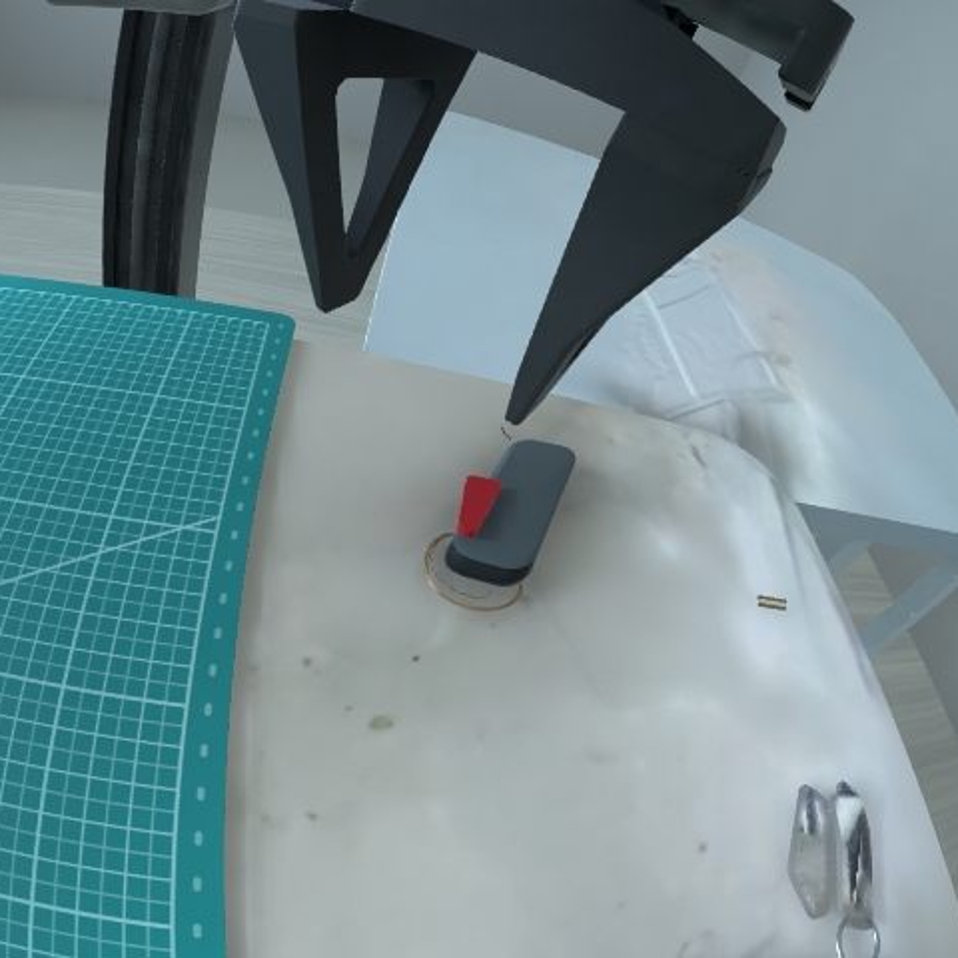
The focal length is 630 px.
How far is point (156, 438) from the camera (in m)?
0.163
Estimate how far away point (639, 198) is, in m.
0.081
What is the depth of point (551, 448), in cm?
21.6
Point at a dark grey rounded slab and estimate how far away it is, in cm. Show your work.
Pixel: (495, 529)
Edge pixels: (463, 491), (550, 526)
Size in the image = sqrt((550 - 463)^2 + (526 - 491)^2) = 94 px
True size: about 2.9 cm
Distance from the camera = focal length * true size / size in the image = 630 * 2.9 / 94 = 19.4 cm
